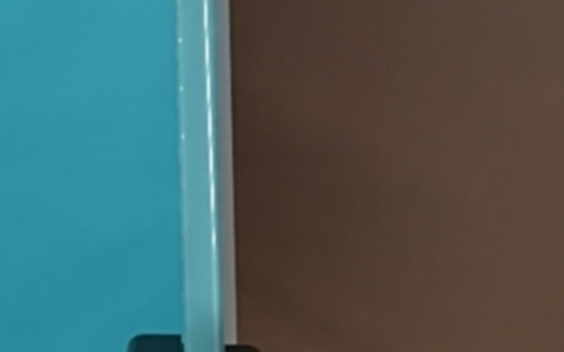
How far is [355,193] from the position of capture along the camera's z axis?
0.278 m

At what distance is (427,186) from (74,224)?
0.068 meters

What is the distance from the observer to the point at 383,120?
0.902 ft

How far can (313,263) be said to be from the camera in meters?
0.281

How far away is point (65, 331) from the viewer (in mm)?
246

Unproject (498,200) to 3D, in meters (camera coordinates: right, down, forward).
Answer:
(0.038, 0.004, 0.275)

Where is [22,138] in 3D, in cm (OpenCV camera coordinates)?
(-4.1, -0.6, 24.0)

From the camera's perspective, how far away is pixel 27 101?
23.9 cm

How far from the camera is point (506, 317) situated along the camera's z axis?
0.914 ft

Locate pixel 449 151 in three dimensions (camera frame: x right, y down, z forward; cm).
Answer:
(3.0, -0.4, 27.4)

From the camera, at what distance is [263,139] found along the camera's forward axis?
0.278m

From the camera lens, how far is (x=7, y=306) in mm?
246

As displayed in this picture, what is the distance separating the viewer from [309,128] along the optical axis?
27.7 cm

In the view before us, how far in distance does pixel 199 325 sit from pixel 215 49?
2.5 cm
